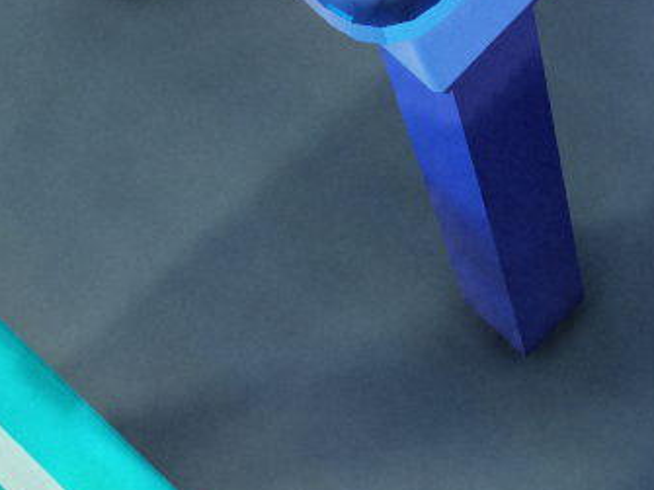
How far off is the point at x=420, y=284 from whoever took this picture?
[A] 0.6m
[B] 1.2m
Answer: [B] 1.2m
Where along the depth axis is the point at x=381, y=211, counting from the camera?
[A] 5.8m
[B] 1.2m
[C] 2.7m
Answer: [B] 1.2m
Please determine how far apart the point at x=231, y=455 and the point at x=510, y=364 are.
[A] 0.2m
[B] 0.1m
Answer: [B] 0.1m
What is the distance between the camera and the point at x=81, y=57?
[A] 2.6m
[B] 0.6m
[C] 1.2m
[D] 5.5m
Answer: [C] 1.2m
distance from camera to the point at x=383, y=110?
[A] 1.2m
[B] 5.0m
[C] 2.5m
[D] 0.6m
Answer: [A] 1.2m
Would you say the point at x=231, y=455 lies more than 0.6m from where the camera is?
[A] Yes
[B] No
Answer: [A] Yes
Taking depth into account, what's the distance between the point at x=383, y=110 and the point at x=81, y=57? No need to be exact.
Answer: 0.1m
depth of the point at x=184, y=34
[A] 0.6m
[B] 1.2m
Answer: [B] 1.2m
